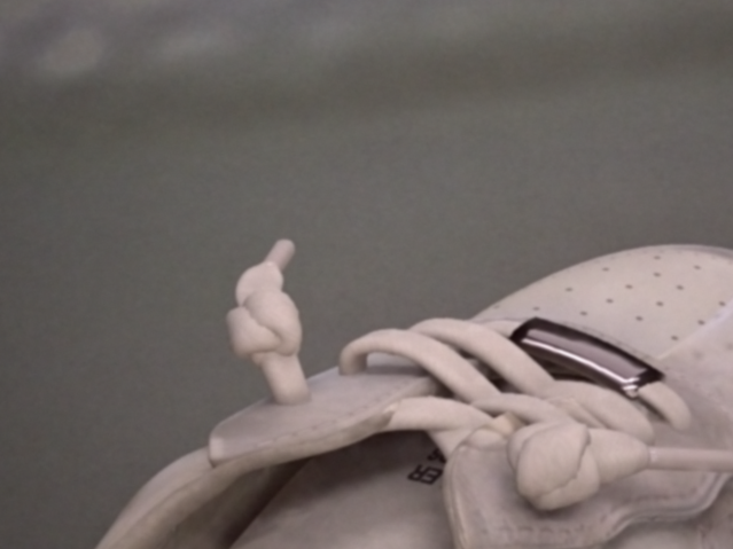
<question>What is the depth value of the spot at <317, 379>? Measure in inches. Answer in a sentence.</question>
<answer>The camera sees the spot at <317, 379> at a depth of 22.3 inches.</answer>
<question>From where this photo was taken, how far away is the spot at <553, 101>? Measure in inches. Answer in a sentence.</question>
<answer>The spot at <553, 101> appears at a camera distance of 28.3 inches.</answer>
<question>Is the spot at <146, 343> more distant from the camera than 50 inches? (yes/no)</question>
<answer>No</answer>
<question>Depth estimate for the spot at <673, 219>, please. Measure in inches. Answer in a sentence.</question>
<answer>The spot at <673, 219> is at a depth of 27.4 inches.</answer>
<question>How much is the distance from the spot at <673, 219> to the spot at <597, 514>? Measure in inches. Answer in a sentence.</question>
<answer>Going straight from the spot at <673, 219> to the spot at <597, 514> covers 6.2 inches.</answer>
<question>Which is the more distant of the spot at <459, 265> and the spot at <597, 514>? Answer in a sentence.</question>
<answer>Comparing how far the spot at <459, 265> and the spot at <597, 514> are from the camera, the farther is the spot at <459, 265>.</answer>
